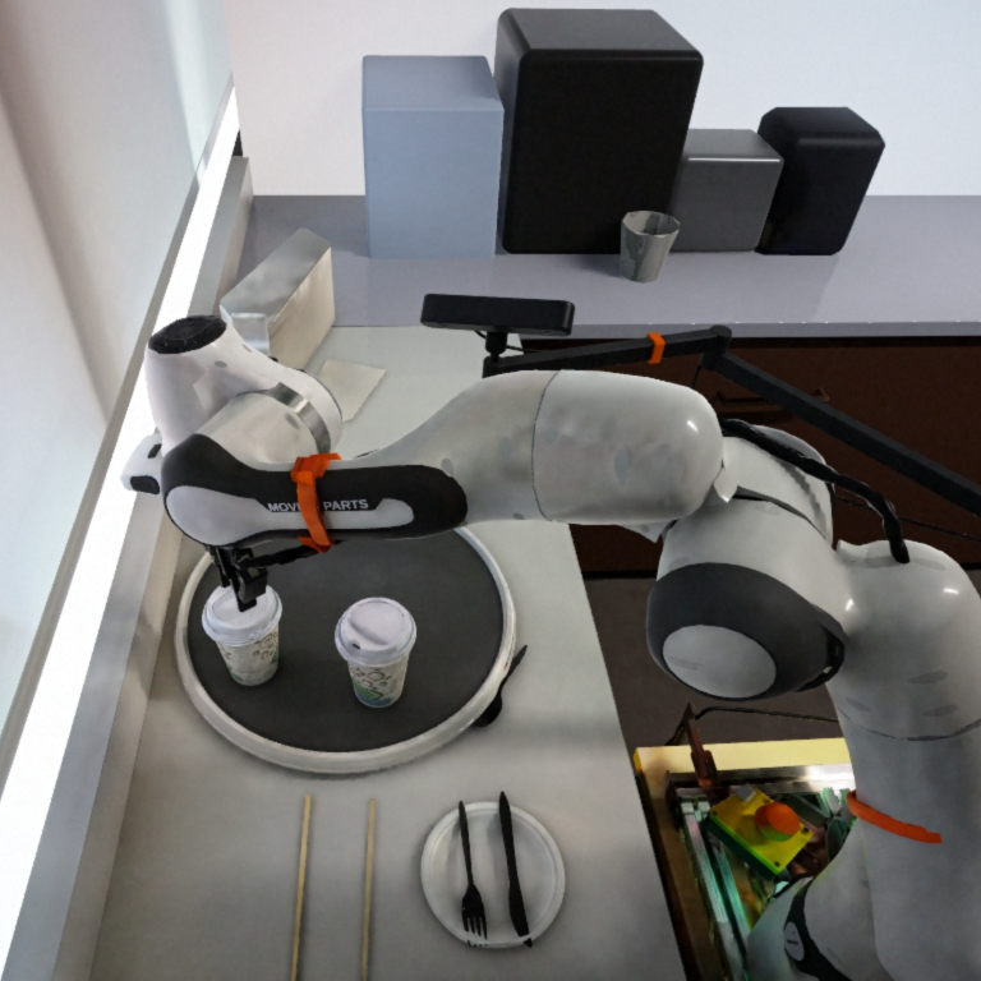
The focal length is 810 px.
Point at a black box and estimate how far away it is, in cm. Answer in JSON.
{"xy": [829, 170], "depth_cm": 175.1}
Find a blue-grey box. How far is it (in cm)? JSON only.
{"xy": [450, 192], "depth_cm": 174.7}
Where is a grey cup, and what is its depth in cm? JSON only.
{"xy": [644, 263], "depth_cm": 175.3}
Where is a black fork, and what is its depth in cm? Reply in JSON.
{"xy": [470, 899], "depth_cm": 84.2}
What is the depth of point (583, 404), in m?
0.534
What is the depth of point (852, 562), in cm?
53.5
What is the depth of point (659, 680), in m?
2.063
